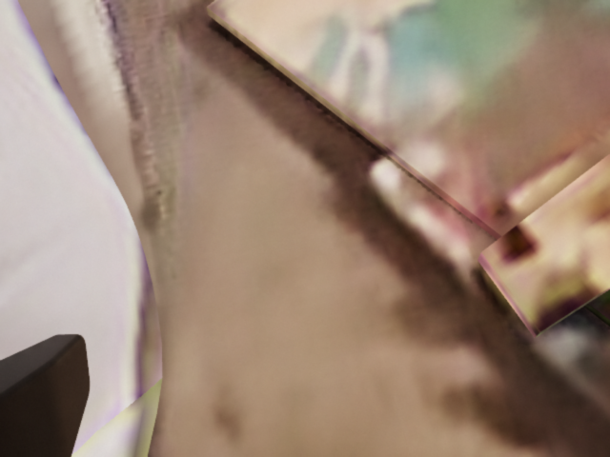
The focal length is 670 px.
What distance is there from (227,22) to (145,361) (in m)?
0.242

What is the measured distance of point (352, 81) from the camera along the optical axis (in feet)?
1.443

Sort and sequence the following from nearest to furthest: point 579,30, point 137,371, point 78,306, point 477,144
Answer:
point 78,306
point 137,371
point 477,144
point 579,30

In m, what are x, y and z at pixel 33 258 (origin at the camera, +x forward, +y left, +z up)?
(0.297, 0.121, -0.013)

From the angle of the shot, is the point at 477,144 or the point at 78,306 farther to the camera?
the point at 477,144

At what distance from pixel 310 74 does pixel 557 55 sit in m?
0.164

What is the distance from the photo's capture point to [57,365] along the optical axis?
0.092m

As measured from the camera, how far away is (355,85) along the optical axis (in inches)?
17.26

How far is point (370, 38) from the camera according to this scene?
45.5 centimetres

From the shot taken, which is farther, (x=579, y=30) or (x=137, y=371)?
(x=579, y=30)

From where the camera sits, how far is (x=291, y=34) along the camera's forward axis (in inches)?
18.07

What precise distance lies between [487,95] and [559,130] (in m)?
0.050

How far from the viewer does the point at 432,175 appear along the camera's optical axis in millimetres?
407

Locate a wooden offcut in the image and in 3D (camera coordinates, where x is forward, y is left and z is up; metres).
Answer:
[561, 260], at (0.362, -0.140, -0.017)

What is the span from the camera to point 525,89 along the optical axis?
0.431 m

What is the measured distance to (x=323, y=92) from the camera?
0.437 m

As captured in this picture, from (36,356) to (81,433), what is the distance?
282 mm

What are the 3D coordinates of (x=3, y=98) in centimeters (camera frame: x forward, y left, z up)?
(26.7, 12.1, 5.2)
